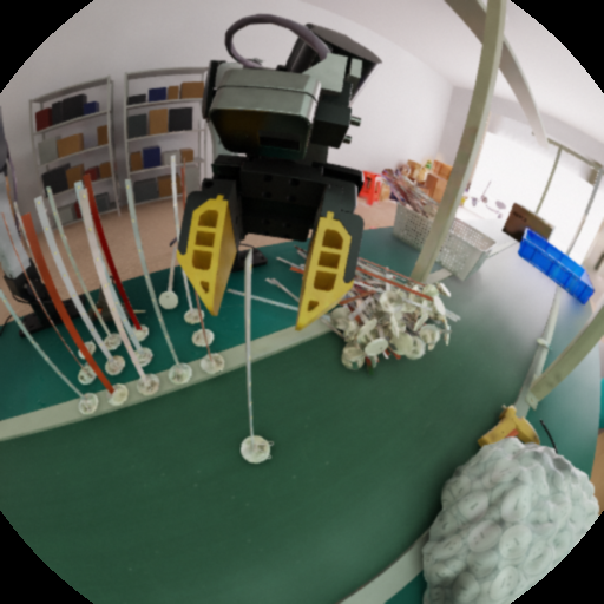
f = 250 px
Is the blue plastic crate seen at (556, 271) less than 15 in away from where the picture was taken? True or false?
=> false
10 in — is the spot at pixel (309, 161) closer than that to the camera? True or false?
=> true
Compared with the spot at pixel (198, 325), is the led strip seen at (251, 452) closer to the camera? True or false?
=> true
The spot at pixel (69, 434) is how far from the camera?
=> roughly 9.2 in
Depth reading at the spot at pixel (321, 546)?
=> roughly 8.0 in
